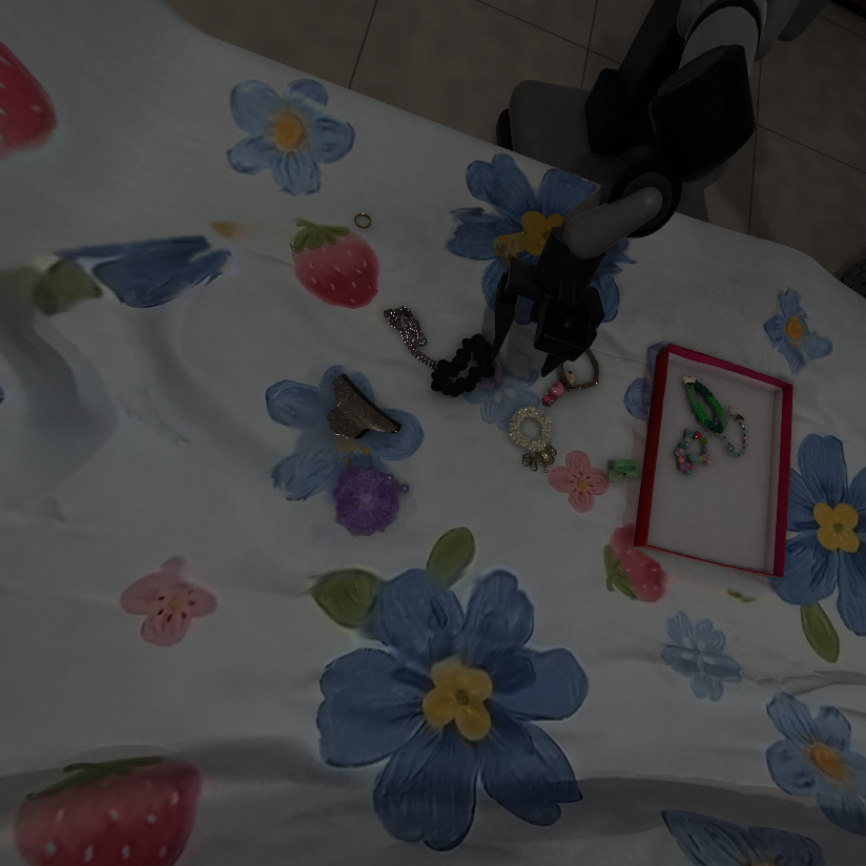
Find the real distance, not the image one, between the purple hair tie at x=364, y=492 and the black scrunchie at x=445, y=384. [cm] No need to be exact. 16
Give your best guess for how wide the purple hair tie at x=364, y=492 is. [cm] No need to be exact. 8
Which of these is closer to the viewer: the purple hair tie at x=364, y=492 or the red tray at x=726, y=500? purple hair tie
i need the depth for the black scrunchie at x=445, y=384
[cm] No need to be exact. 52
